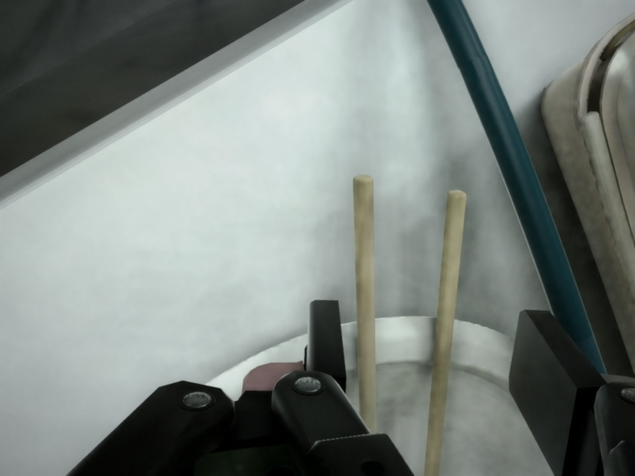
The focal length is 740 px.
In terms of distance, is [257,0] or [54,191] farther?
[257,0]

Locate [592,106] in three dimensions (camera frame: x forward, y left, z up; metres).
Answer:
(0.258, -0.096, 0.046)

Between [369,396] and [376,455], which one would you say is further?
[369,396]

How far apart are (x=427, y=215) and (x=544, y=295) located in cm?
6.3

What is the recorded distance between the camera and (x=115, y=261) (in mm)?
196

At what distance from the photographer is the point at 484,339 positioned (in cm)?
23.1

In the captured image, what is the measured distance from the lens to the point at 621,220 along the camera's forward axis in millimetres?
212

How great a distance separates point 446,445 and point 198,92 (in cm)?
14.9

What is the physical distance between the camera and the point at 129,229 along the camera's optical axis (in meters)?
0.196

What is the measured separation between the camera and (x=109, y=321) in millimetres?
198

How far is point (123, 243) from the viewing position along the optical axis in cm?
19.6

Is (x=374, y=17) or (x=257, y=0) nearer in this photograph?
(x=374, y=17)

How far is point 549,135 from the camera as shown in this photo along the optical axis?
0.817 feet

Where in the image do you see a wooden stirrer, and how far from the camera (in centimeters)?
[367, 334], 20.2 centimeters

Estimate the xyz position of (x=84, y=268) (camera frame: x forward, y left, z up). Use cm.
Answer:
(19.2, 6.1, -0.8)

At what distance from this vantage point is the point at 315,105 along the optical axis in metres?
0.213

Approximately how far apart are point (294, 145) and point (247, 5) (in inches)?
12.91

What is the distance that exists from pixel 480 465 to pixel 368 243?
120mm
